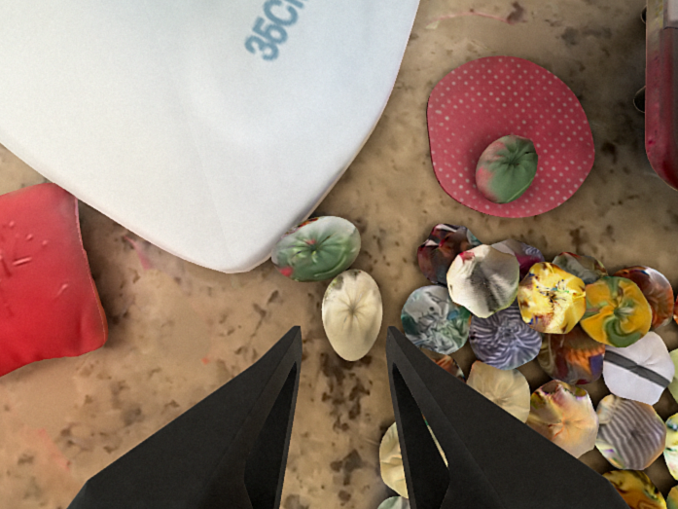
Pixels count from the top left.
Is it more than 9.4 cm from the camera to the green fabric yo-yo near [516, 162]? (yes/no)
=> Yes.
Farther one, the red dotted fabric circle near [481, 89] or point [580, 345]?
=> The red dotted fabric circle near [481, 89].
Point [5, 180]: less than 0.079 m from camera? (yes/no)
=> No.
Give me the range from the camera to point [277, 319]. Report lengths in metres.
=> About 0.139 m.
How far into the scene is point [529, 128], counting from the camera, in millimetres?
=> About 153 mm.
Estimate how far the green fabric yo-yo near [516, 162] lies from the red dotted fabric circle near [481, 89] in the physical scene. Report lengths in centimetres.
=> About 5.5 cm.
